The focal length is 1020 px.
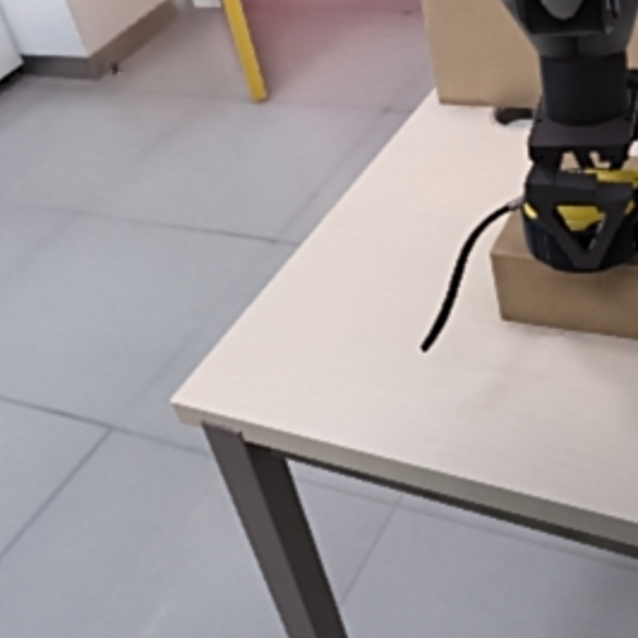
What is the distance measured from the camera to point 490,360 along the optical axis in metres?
0.782

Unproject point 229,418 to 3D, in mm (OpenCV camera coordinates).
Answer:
(-68, 76, 806)

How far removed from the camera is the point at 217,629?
156.1 cm

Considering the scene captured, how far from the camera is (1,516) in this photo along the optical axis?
1850 mm

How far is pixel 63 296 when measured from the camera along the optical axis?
2.338m

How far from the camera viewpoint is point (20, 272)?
245.8cm

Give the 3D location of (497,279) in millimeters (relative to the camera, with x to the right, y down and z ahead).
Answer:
(140, -32, 785)

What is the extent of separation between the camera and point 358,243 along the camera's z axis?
942 mm

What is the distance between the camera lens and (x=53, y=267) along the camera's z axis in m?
2.441

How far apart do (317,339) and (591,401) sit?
23.6 cm

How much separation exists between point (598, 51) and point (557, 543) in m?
1.060

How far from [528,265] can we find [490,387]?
97mm

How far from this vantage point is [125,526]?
1.762 meters

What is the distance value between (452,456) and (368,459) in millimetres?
64
